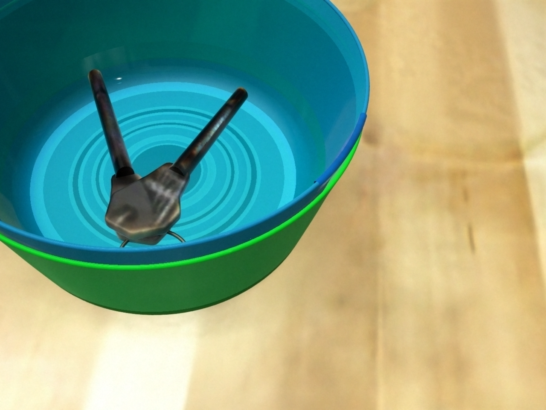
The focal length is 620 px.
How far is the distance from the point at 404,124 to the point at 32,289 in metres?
0.142

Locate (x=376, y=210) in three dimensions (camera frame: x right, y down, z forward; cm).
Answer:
(3.5, 0.2, 21.1)

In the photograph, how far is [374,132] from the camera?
233mm

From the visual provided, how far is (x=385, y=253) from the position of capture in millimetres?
201

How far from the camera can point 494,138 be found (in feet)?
0.765

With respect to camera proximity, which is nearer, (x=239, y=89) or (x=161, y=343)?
(x=161, y=343)

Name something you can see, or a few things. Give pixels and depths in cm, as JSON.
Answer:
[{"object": "green bowl", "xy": [109, 291], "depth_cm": 15.8}]

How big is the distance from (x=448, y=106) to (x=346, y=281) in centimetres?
9.0

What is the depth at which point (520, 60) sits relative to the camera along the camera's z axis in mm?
261

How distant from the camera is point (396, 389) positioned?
17.4cm

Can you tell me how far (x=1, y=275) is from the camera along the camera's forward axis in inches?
7.49

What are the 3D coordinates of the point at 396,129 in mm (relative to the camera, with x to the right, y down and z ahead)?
(46, -28, 234)

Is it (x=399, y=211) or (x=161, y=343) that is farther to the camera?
(x=399, y=211)

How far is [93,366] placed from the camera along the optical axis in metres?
0.174

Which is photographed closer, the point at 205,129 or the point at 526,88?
the point at 205,129

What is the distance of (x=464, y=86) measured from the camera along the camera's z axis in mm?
250

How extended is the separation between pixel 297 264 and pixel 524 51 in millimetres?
146

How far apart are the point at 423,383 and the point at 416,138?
0.094 m
